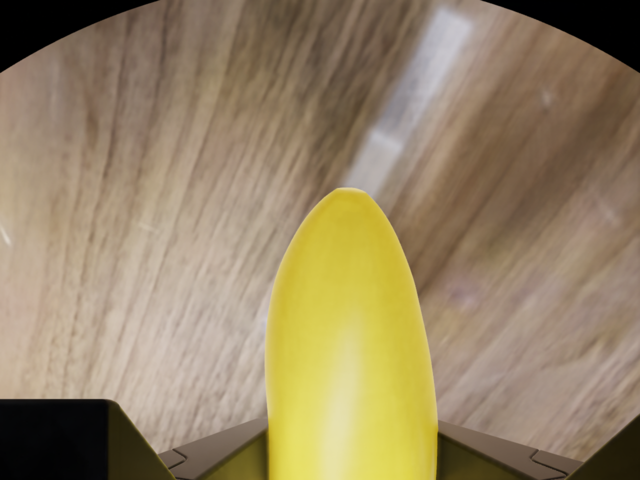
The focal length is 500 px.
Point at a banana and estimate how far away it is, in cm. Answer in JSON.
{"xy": [357, 280], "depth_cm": 7.4}
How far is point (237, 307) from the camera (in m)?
0.157
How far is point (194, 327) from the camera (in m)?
0.162
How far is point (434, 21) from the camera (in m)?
0.122
